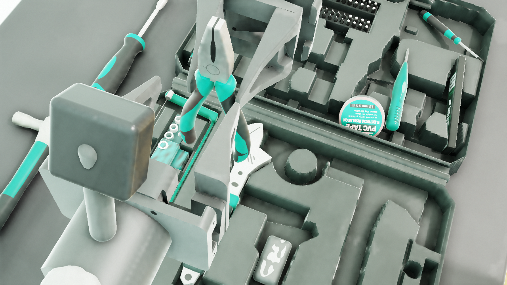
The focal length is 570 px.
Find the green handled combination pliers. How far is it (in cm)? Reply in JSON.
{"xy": [213, 44], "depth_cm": 37.5}
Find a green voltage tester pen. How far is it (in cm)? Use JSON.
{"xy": [395, 104], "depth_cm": 65.6}
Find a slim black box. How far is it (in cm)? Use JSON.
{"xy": [452, 111], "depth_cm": 66.8}
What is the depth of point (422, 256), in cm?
56.9
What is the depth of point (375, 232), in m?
0.580
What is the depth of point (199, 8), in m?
0.434
